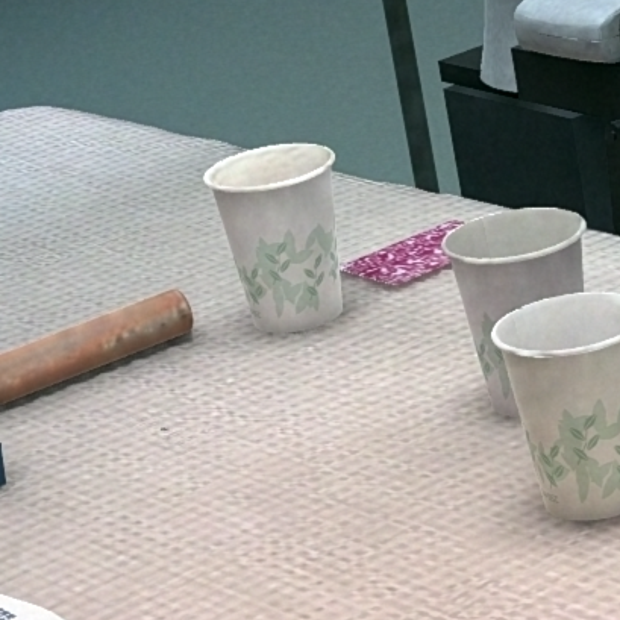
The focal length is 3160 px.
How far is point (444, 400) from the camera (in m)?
1.608
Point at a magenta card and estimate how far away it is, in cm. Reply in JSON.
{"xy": [390, 261], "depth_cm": 180.7}
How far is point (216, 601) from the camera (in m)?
1.427
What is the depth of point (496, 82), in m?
2.077
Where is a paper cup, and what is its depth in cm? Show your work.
Pixel: (267, 217)
Edge pixels: (268, 147), (278, 333)
Apparent span = sqrt((278 - 268)^2 + (333 - 147)^2) = 186 px
True span ≈ 10.6 cm
Depth = focal length * true span / apparent span = 3160 * 10.6 / 186 = 180.1 cm
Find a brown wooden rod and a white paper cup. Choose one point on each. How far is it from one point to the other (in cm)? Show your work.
Brown wooden rod: at (128, 322), depth ≈ 172.2 cm
White paper cup: at (576, 399), depth ≈ 141.4 cm
Gap across the image ≈ 24.9 cm
Depth gap = 172.2 - 141.4 = 30.8 cm
Straight-line distance = sqrt(gap across the image^2 + depth gap^2) = sqrt(24.9^2 + 30.8^2) = 39.6 cm
